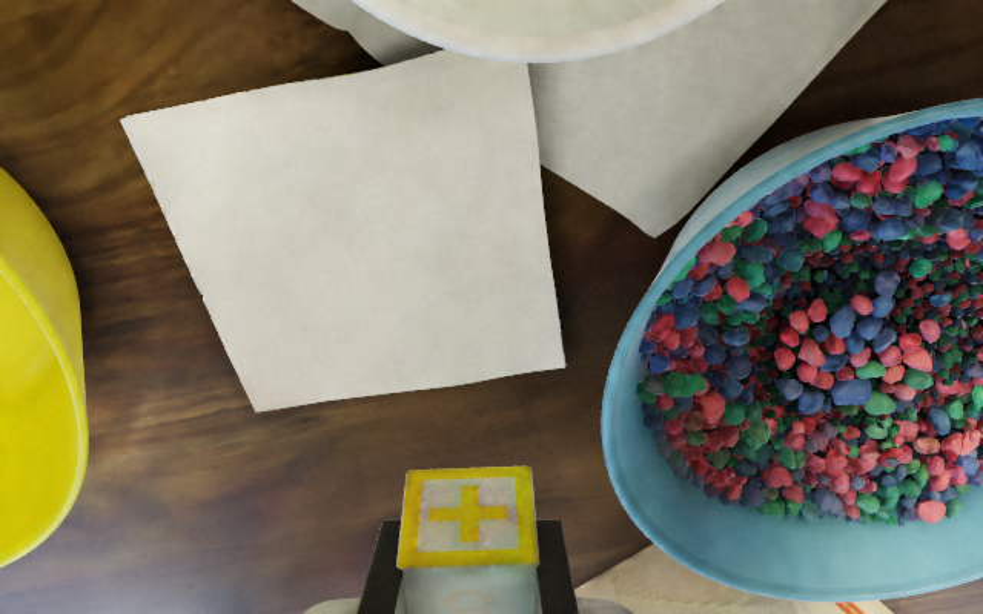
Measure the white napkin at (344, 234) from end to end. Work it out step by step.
Actual size ~ 12.1 cm
Edge pixels: (186, 260), (543, 202)
Size in the image = sqrt((543 - 186)**2 + (260 - 202)**2) = 362 px
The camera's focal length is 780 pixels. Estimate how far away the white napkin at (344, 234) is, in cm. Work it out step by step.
Distance from the camera = focal length * actual size / size in the image = 780 * 12.1 / 362 = 26.1 cm
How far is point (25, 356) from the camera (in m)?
0.281
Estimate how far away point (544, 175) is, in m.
0.250
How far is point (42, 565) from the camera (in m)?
0.353
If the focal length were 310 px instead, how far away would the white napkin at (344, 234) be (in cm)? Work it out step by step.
Distance from the camera = focal length * actual size / size in the image = 310 * 12.1 / 362 = 10.4 cm
